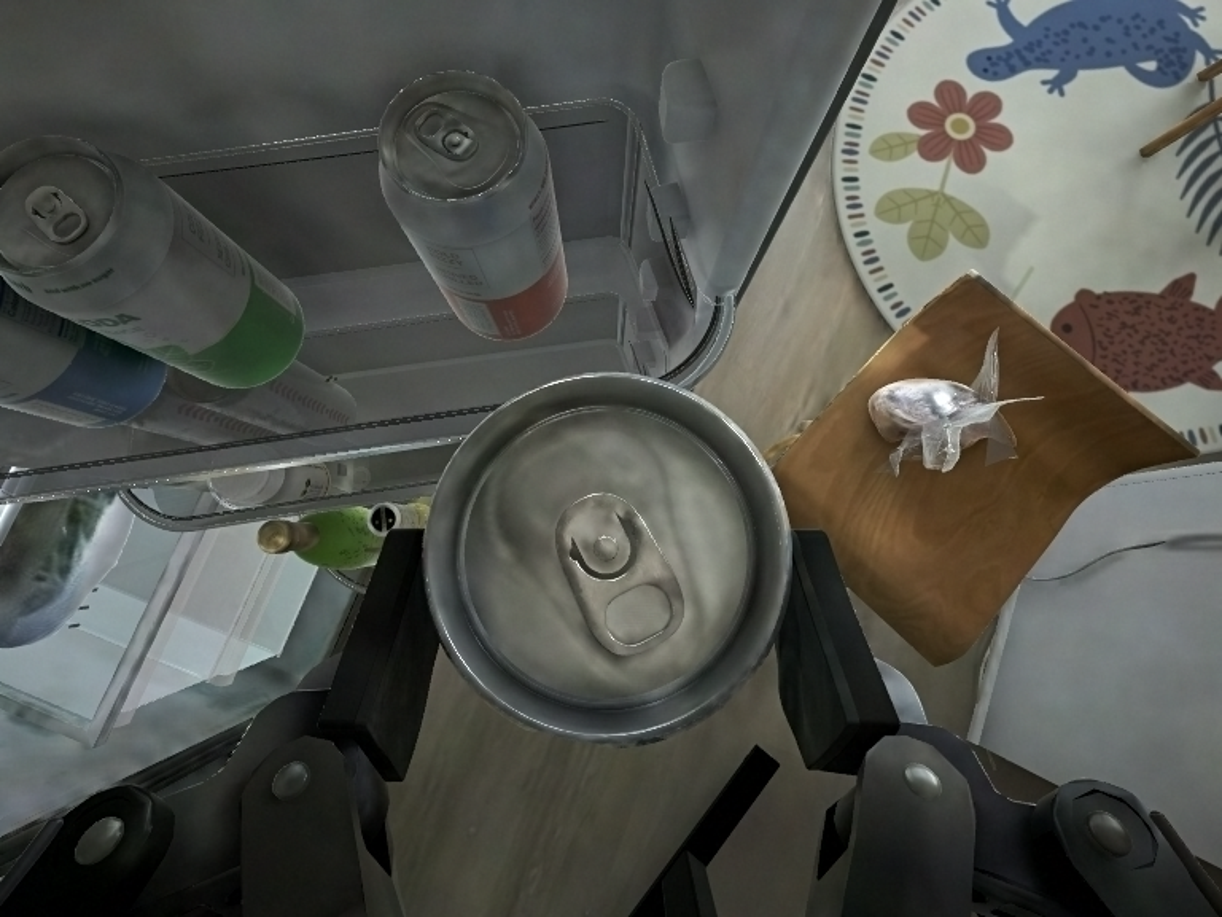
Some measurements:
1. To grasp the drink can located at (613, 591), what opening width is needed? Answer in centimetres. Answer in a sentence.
The width of the drink can located at (613, 591) is 5.5 centimeters.
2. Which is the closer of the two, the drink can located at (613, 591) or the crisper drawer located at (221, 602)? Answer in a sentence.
Comparing the drink can located at (613, 591) and the crisper drawer located at (221, 602), the smaller distance from the camera belongs to the drink can.
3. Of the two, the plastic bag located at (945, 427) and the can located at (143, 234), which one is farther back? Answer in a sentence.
Ranking the plastic bag located at (945, 427) and the can located at (143, 234) by depth, the farther comes out as the plastic bag.
